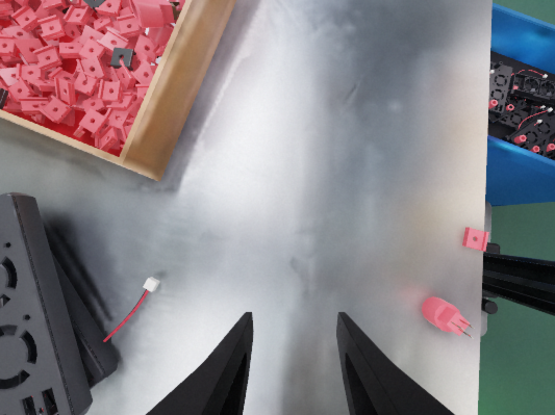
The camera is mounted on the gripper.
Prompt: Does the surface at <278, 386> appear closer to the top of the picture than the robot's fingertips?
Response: no

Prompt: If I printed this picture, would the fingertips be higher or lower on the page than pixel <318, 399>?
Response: higher

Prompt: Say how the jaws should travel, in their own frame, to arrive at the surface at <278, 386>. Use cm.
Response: 1.0 centimeters left; 7.9 centimeters down; 2.0 centimeters forward

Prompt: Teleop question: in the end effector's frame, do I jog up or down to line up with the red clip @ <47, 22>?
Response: up

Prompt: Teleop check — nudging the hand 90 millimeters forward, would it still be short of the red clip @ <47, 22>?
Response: yes

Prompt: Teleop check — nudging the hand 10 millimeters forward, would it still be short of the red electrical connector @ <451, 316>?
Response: yes

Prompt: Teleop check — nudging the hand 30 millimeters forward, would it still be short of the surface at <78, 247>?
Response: yes

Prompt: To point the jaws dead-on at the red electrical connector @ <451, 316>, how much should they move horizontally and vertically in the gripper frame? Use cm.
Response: 9.4 centimeters right; 2.1 centimeters down

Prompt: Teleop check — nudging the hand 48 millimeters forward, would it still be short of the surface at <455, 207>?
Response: yes

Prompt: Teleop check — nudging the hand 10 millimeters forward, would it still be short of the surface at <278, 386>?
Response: yes

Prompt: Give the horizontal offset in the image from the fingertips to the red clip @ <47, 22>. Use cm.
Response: 17.7 centimeters left

